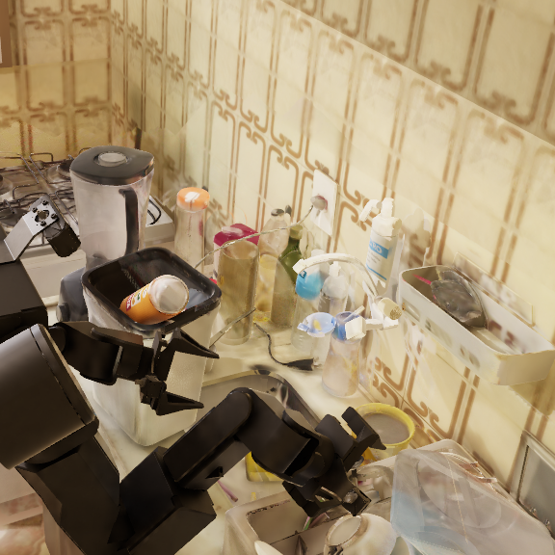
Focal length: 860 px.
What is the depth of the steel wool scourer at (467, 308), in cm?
137.1
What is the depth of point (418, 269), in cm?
144.5
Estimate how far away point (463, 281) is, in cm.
141.4
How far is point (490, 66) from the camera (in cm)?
128.2
